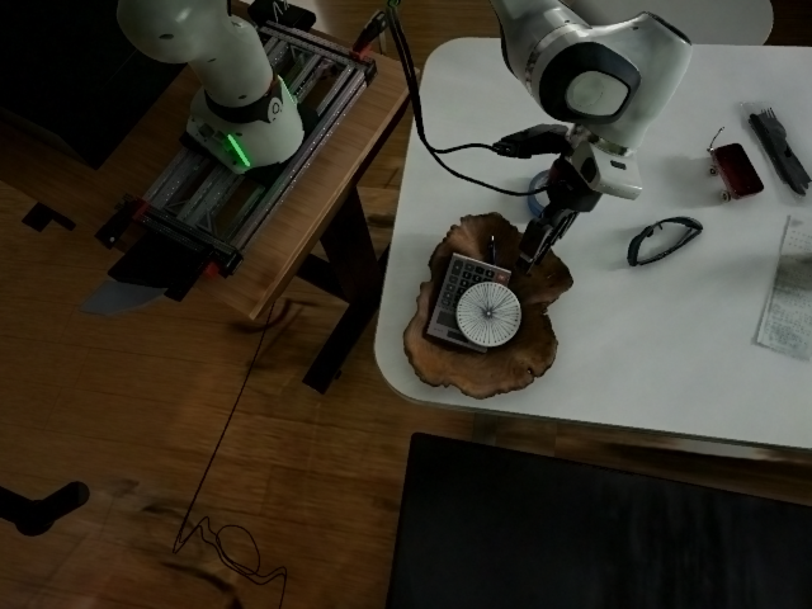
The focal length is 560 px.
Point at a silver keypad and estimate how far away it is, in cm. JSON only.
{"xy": [459, 274], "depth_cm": 91.2}
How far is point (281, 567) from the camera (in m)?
1.476
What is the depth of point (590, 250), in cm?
95.8
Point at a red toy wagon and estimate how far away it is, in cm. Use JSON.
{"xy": [733, 155], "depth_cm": 96.4}
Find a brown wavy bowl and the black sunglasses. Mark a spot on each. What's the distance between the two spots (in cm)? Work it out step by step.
Brown wavy bowl: pixel (551, 283), depth ~ 90.4 cm
Black sunglasses: pixel (675, 220), depth ~ 95.2 cm
Offset in the image plane ~ 25.1 cm
Depth offset = 95.2 - 90.4 = 4.8 cm
Total distance = sqrt(offset in the image plane**2 + depth offset**2) = sqrt(25.1**2 + 4.8**2) = 25.6 cm
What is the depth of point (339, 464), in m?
1.571
